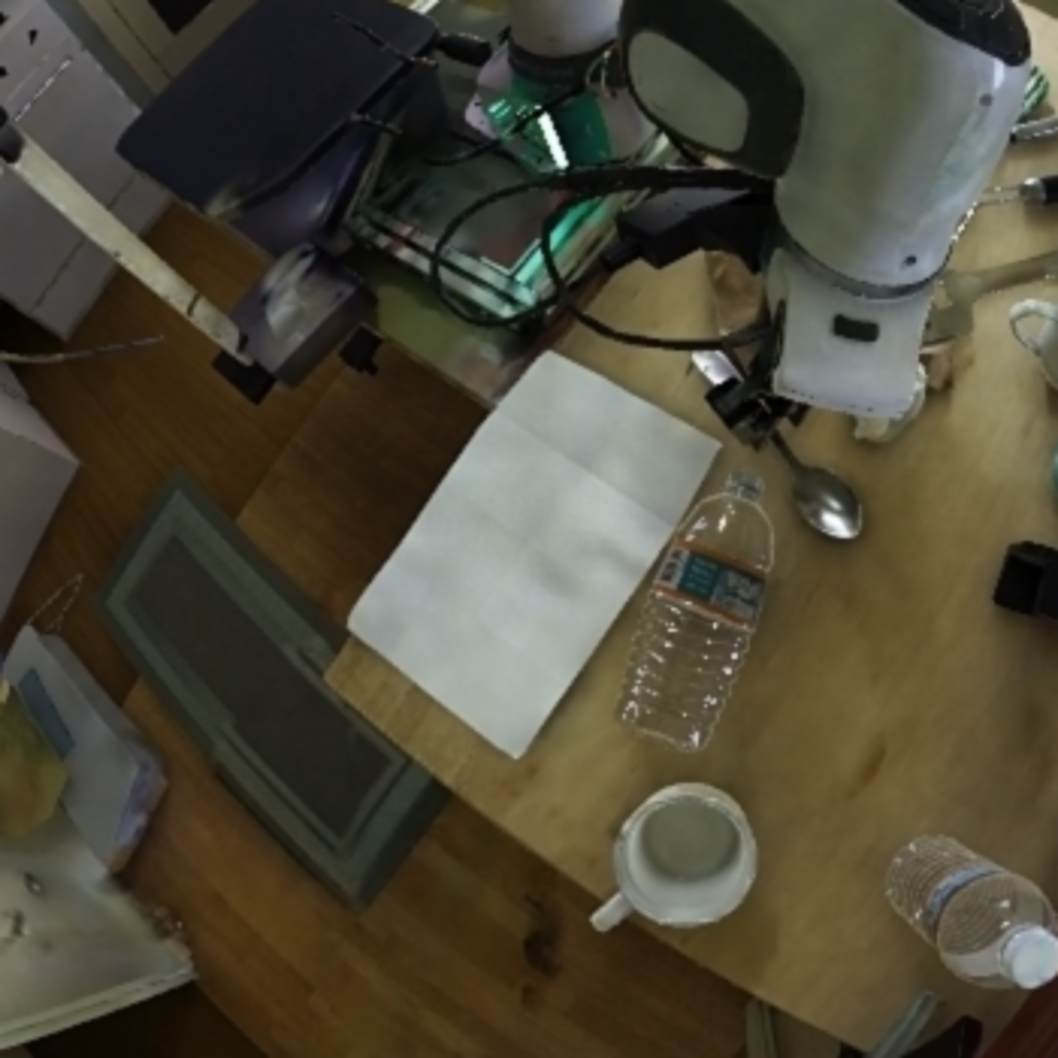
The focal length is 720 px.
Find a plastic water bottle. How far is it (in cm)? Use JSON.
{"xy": [654, 696], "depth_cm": 43.6}
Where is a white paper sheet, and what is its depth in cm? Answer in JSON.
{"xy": [603, 506], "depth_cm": 53.6}
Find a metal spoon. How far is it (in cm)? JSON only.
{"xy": [844, 515], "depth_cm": 50.2}
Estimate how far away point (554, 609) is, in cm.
51.9
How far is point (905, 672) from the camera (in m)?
0.467
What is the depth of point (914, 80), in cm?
20.0
